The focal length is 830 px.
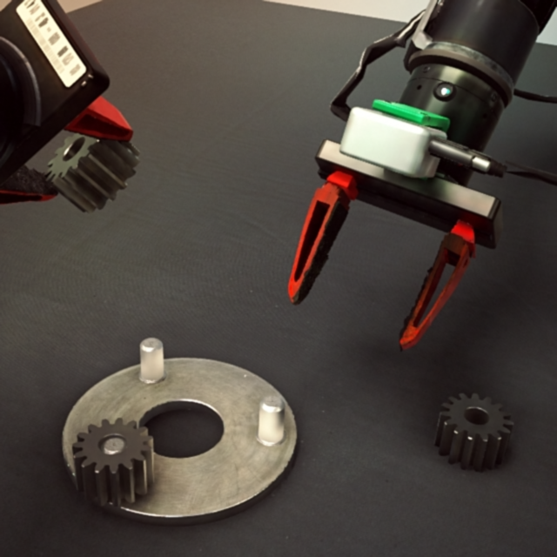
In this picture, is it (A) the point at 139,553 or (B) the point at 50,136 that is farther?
(A) the point at 139,553

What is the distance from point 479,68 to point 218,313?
261mm

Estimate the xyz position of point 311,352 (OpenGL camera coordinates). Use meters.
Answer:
(0.023, -0.051, -0.577)

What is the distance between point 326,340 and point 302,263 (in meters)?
0.122

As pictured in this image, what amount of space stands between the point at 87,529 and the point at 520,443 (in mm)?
260

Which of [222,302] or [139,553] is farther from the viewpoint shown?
[222,302]

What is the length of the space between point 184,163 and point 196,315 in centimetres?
27.4

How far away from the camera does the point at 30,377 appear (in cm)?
53.9

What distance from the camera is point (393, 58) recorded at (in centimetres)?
118.4

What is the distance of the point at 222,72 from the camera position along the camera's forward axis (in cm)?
109.3

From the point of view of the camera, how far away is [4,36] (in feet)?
1.069

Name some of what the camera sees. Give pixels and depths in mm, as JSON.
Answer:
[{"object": "metal gear", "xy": [88, 163], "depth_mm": 400}, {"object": "silver carrier plate", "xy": [256, 435], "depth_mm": 489}]

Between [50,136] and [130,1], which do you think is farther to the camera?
[130,1]

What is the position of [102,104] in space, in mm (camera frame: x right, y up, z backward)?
(-80, 79, -378)

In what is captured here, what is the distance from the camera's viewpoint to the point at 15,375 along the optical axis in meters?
0.539

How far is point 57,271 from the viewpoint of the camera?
65.0cm

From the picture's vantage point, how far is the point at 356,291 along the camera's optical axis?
646 mm

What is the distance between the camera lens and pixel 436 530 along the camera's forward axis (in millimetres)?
445
